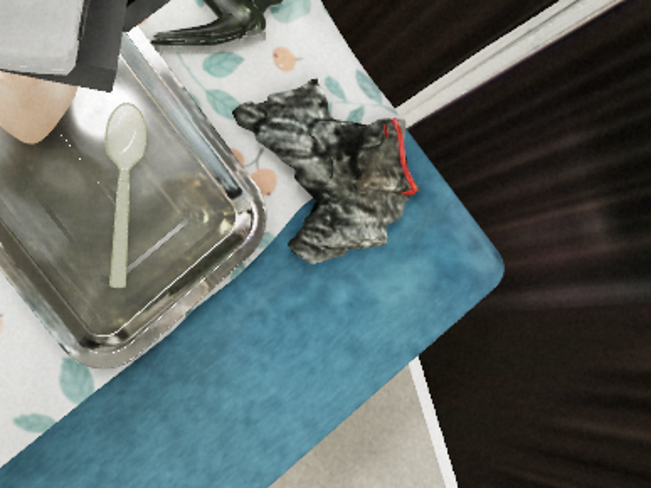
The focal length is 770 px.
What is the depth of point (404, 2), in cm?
91.6
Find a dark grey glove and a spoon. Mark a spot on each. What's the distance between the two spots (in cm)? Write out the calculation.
Dark grey glove: pixel (377, 184), depth ≈ 60.7 cm
Spoon: pixel (125, 128), depth ≈ 58.1 cm
Offset in the image plane ≈ 19.9 cm
Depth offset = 60.7 − 58.1 = 2.6 cm
Distance = √(offset in the image plane² + depth offset²) = √(19.9² + 2.6²) = 20.1 cm
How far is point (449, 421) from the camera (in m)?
1.303
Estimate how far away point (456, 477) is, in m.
1.341
